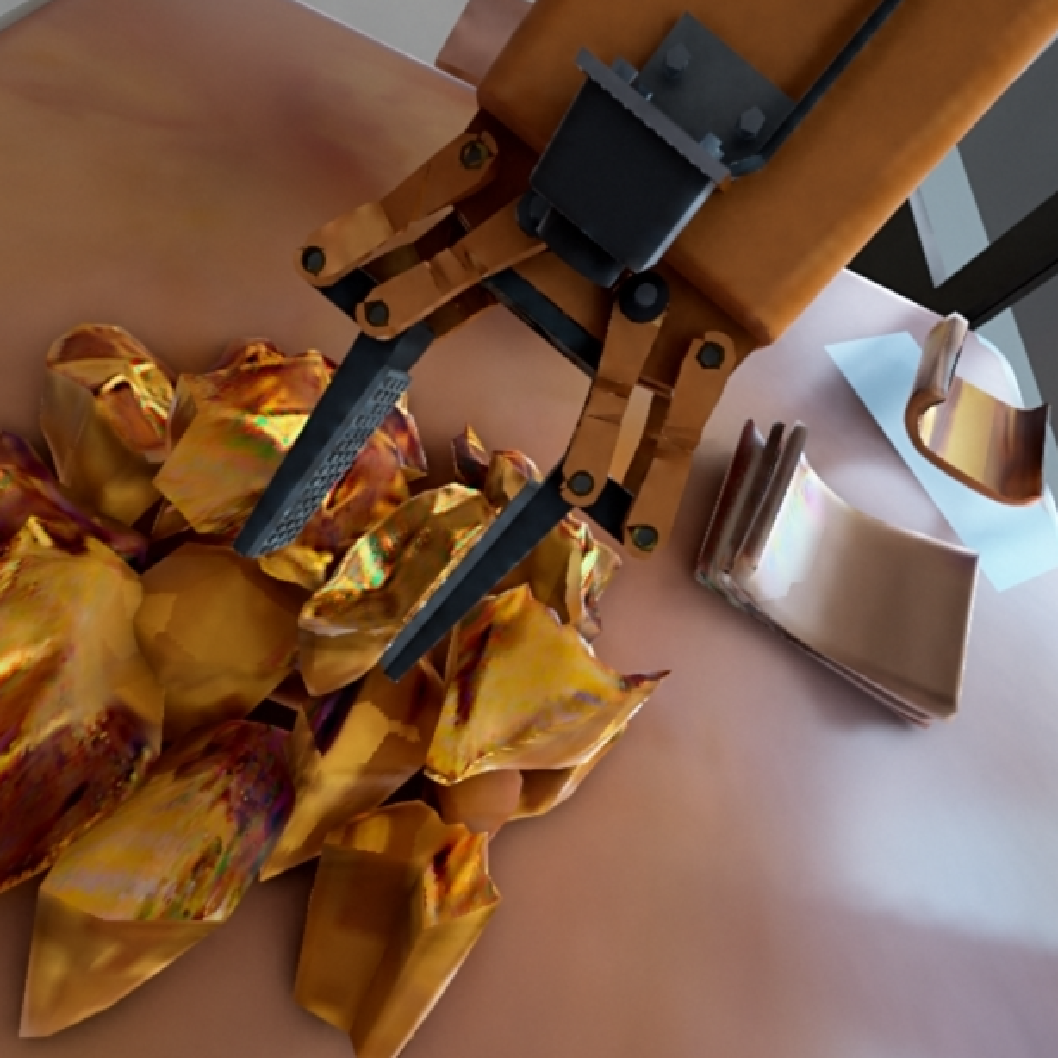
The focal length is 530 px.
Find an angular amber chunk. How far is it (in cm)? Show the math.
Position in the image: (376, 927)
Endpoints: (319, 1016), (442, 822)
Span in pixels = √((442 − 319)² + (1016 − 822)²) = 230 px
Real span ≈ 7.3 cm
Distance = focal length × real span / span in pixels = 530 × 7.3 / 230 = 16.8 cm
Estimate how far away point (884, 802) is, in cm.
26.5
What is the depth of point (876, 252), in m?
1.02
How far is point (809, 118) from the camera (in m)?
0.10
